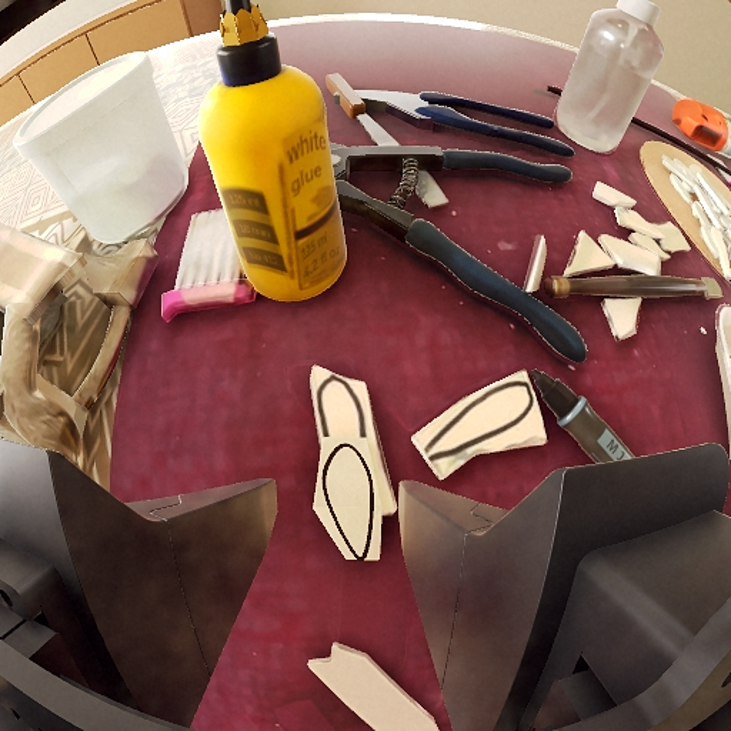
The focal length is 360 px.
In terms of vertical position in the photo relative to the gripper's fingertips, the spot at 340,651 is further down.
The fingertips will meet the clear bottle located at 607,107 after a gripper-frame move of 18.6 centimetres right, 22.6 centimetres up and 8.0 centimetres forward.
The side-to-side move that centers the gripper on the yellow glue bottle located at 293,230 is 1.7 centimetres left.
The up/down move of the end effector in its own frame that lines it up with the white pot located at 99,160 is 13.6 centimetres up.
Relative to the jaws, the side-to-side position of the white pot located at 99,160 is 12.0 centimetres left.
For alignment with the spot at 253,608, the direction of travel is left.
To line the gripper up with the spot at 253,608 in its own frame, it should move 3.4 centimetres left and 5.4 centimetres down.
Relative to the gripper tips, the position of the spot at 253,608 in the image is lower.
